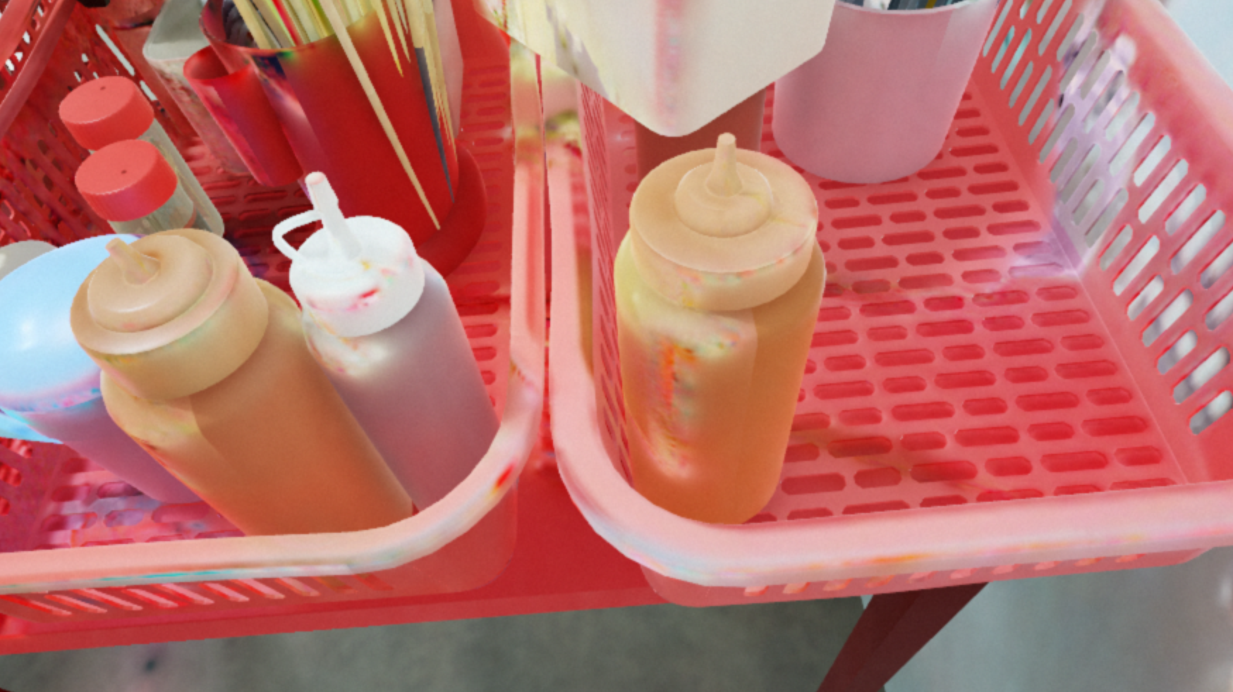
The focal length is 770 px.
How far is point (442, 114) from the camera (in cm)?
42.2
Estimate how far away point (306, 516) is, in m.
0.297
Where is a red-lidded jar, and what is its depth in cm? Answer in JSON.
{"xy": [116, 97], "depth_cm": 40.9}
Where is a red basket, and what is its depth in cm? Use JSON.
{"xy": [721, 567], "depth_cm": 24.4}
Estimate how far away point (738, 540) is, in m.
0.248
